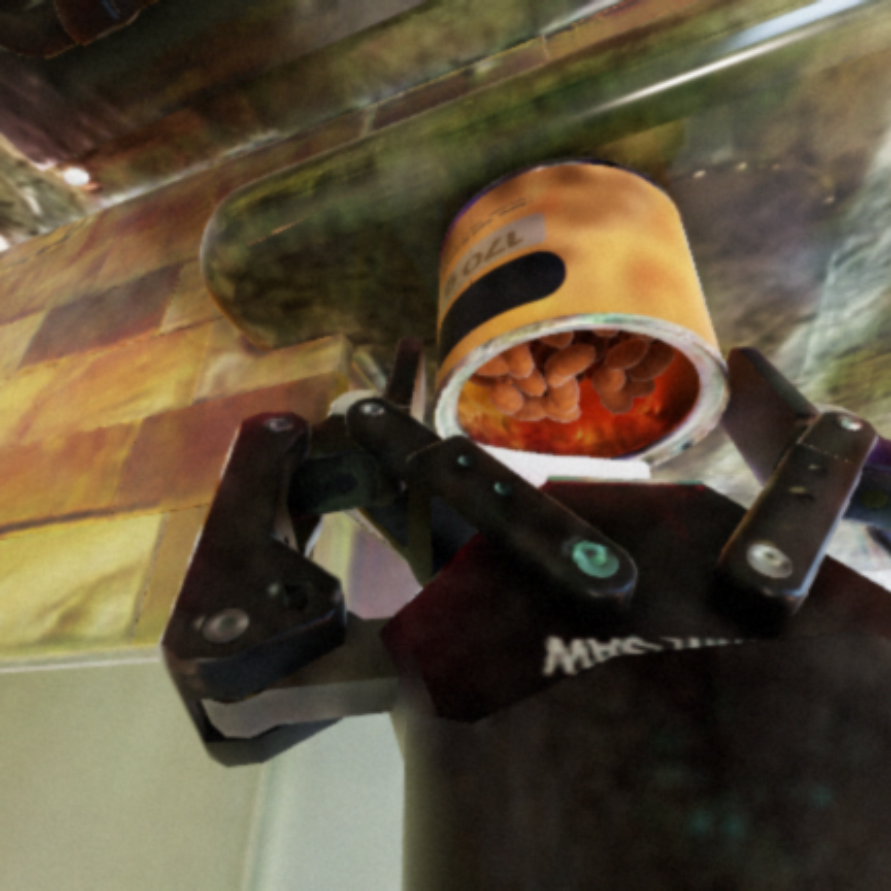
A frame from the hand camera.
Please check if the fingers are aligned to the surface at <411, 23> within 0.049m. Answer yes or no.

No.

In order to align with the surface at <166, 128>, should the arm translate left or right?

left

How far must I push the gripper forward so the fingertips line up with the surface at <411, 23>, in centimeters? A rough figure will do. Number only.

19

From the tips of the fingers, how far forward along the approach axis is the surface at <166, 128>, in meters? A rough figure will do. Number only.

0.22

